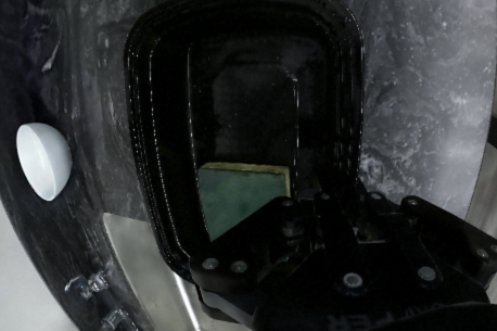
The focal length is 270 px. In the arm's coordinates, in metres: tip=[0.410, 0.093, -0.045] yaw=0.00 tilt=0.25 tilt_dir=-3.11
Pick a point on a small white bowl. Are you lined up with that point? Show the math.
Small white bowl: at (46, 147)
Where the gripper would land: (337, 153)
Gap right in the image ≈ -0.338 m
Gap up in the image ≈ 0.004 m
Image right, in the arm's axes = (cos(yaw), sin(yaw)) = (cos(0.00), sin(0.00)) = (1.000, 0.000)
Image up, in the arm's axes = (-sin(yaw), cos(yaw)) = (0.000, 1.000)
Move = gap right · image right + gap up · image up = -0.338 · (1.000, 0.000) + 0.004 · (0.000, 1.000) = (-0.338, 0.004) m
Target = tip + move = (0.410, 0.093) + (-0.338, 0.004) = (0.072, 0.097) m
Length of the move = √((-0.338)² + 0.004²) = 0.338 m
Lined up (within 0.02 m)? 0.338 ≥ 0.02, so no
